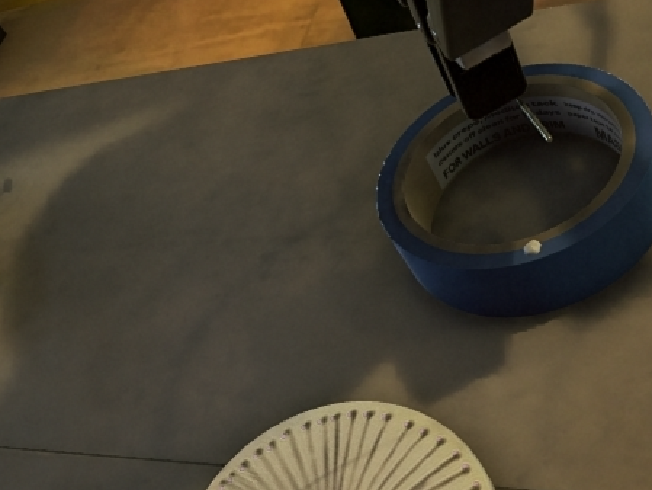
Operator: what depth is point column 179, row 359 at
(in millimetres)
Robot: 366
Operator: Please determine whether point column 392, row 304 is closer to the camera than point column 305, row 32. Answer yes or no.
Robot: Yes.
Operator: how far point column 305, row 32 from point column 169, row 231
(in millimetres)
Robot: 1546
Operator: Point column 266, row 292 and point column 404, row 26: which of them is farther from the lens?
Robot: point column 404, row 26
